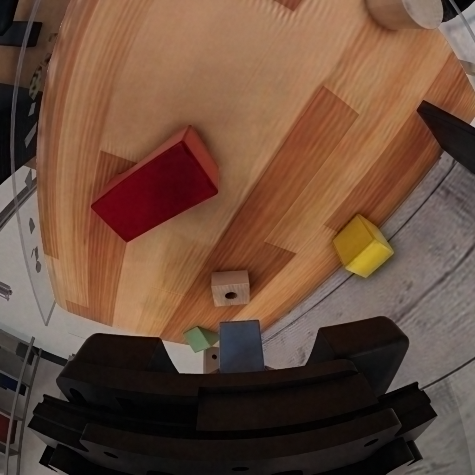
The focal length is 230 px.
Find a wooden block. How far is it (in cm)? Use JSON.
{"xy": [232, 287], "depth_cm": 17.5}
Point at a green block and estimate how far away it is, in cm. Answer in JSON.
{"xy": [205, 336], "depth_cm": 24.1}
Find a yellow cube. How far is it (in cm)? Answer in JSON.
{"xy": [360, 237], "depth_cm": 14.1}
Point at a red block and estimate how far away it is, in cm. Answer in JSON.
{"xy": [163, 173], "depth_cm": 9.4}
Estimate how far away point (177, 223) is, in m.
0.149
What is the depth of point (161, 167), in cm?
9.2
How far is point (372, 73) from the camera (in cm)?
8.8
